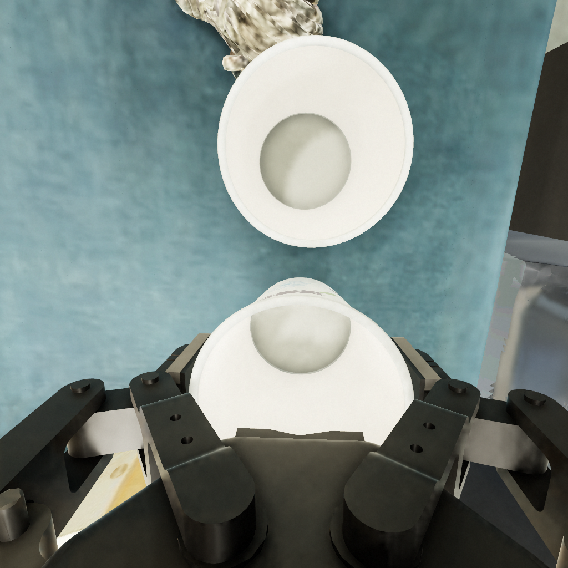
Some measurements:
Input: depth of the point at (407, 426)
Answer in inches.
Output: 3.1 in
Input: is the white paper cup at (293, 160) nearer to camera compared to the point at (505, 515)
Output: Yes
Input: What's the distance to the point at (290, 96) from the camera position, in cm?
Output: 16.9 cm
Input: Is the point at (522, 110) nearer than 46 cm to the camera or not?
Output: Yes
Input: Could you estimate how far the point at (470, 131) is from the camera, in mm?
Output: 204 mm
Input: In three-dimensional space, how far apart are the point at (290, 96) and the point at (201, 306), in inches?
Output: 5.4 in
